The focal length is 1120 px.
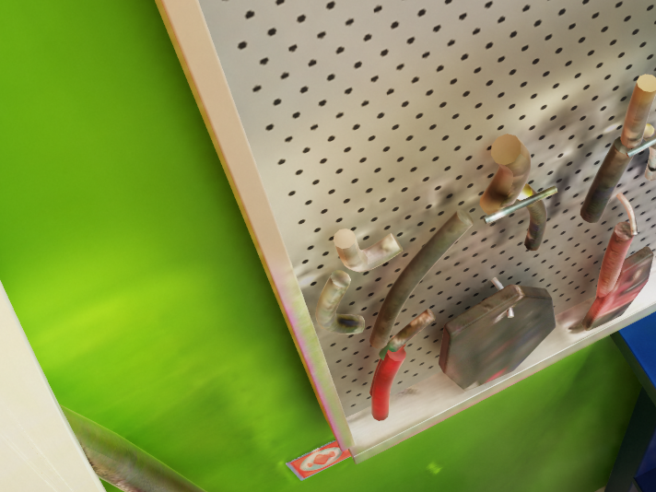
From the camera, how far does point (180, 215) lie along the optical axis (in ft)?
2.133

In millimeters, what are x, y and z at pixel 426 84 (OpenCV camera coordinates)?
(54, -88, 611)

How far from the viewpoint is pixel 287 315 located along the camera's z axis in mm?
710

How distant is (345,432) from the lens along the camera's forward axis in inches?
36.76

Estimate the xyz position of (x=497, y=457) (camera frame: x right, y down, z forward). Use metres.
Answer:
(0.213, 0.266, 1.406)

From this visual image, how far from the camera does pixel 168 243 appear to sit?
67.0cm

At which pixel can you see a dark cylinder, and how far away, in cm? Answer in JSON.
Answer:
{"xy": [621, 157], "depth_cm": 73.2}

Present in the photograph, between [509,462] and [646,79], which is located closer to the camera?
[646,79]

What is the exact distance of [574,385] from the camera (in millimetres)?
1294

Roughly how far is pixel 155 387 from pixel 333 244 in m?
0.198

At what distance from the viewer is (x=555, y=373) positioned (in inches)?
48.14

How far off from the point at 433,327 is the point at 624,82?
279 millimetres

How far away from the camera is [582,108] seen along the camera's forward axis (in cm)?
71.0

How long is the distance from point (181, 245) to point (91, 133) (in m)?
0.137

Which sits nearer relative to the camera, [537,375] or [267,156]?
[267,156]

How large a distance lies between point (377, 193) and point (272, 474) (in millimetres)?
487

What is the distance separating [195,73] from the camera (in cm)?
48.0

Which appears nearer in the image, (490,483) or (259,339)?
(259,339)
